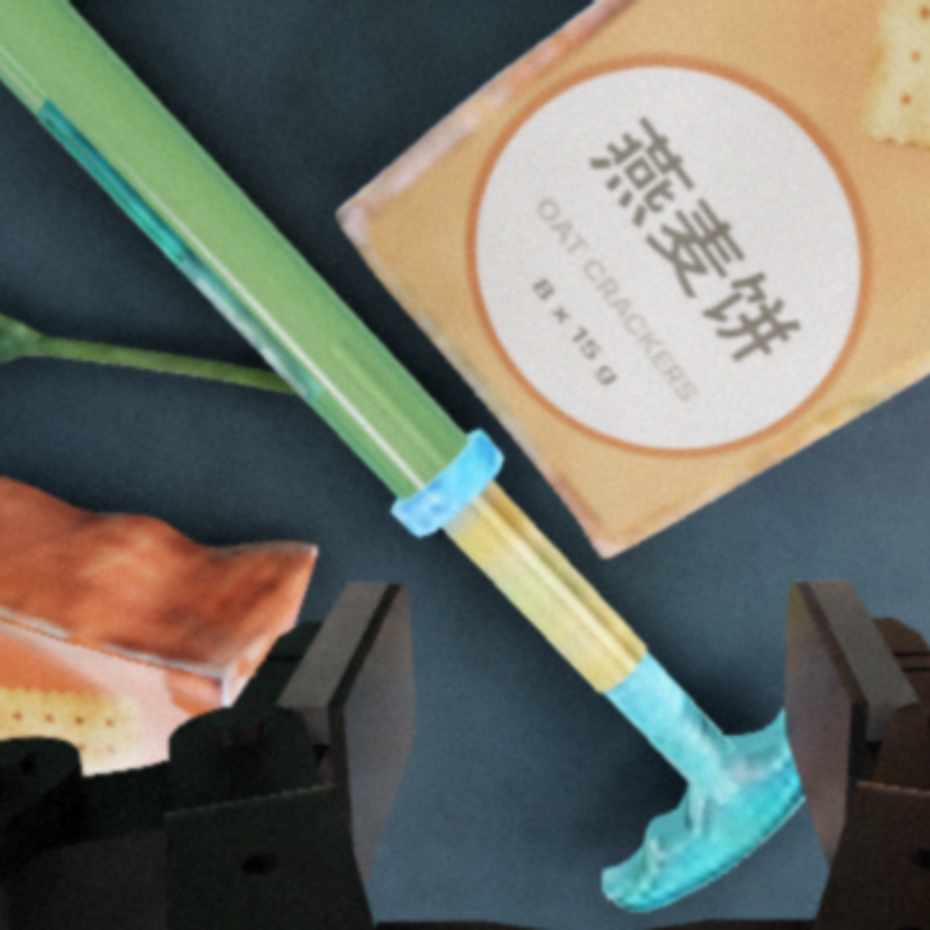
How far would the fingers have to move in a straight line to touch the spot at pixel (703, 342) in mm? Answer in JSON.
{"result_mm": 113}
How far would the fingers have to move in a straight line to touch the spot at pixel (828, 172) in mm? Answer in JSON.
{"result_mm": 118}
